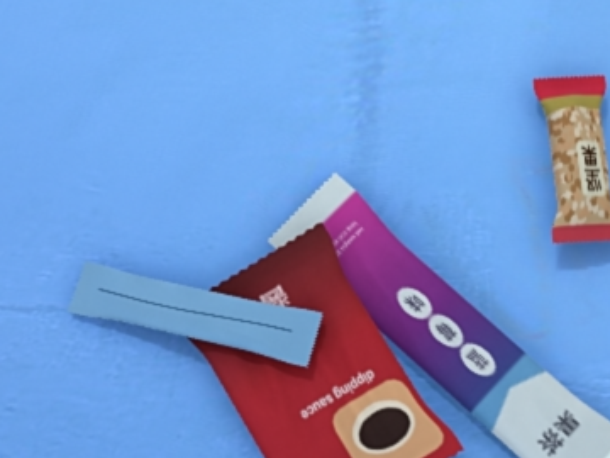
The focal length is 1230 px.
how far is the light blue stick sachet at column 117, row 299 from the spot at pixel column 561, row 207 in real life
In centimeters, please. 16.9
Camera distance of the spot at pixel column 354, row 362 in centimeters? 43.8
how far apart the spot at pixel column 329, row 435 and the spot at pixel column 514, row 360
In centimeters, please. 7.3
What distance separates the light blue stick sachet at column 117, row 299 from the camera in centimeters? 45.4
please estimate depth for the spot at pixel column 514, row 360
In centimeters, please. 44.5
